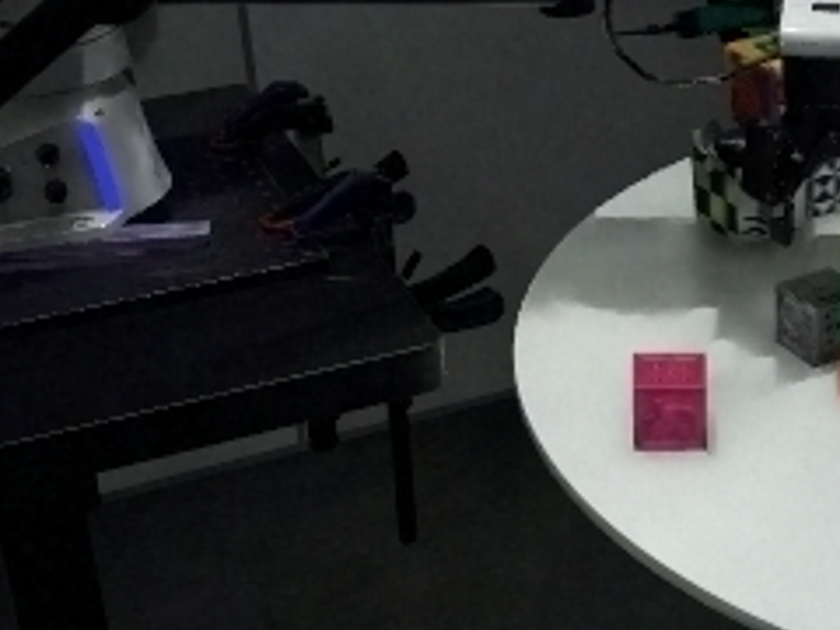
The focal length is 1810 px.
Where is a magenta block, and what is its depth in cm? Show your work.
Position in the image: (659, 400)
Edge pixels: (670, 354), (670, 451)
Span in pixels = 451 − 354 = 97 px
Physical span ≈ 7.2 cm
Depth = focal length × physical span ÷ span in pixels = 1810 × 7.2 ÷ 97 = 134.4 cm
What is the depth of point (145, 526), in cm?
254.0
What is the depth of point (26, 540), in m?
1.492
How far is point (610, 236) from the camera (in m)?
1.643
